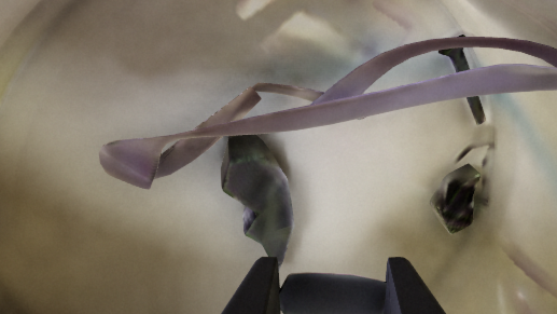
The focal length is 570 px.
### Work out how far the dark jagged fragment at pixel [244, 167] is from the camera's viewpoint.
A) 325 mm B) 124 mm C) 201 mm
B) 124 mm

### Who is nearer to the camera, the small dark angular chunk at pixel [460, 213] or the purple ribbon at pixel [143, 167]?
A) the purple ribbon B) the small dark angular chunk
A) the purple ribbon

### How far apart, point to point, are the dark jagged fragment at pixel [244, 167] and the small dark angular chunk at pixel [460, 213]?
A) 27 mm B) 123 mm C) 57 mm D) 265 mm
C) 57 mm

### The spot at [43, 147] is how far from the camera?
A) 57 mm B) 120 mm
B) 120 mm

